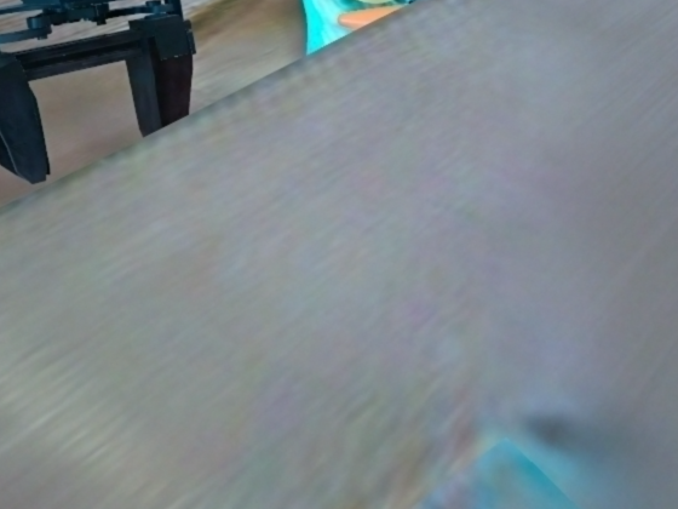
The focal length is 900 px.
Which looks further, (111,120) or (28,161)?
(111,120)

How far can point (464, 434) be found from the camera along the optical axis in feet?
0.700

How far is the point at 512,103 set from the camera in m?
0.323

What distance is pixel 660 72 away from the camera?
0.361m

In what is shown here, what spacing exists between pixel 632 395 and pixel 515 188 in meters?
0.082

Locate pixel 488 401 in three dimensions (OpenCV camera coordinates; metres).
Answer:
(0.037, 0.036, 0.222)

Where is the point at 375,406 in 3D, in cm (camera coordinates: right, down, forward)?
(0.9, 3.6, 21.4)

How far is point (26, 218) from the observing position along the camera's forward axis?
0.237m

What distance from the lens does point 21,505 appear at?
0.180 meters

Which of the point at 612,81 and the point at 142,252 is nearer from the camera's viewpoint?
the point at 142,252

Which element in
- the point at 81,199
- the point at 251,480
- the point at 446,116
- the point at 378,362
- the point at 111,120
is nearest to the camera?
the point at 251,480

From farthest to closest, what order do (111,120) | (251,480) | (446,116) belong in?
(111,120), (446,116), (251,480)

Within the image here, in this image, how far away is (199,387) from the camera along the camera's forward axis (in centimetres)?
20.9

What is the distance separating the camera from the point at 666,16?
0.399 m

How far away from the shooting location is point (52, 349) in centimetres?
20.9

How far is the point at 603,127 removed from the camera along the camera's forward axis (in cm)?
32.3

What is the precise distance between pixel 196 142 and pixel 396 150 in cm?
6.4

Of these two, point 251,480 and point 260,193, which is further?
point 260,193

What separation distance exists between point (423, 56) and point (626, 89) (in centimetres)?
8.1

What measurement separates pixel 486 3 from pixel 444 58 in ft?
0.180

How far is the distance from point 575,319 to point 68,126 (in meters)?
0.328

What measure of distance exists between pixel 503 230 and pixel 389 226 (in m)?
0.036

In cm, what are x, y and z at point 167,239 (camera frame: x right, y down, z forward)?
(-4.6, -0.4, 24.1)
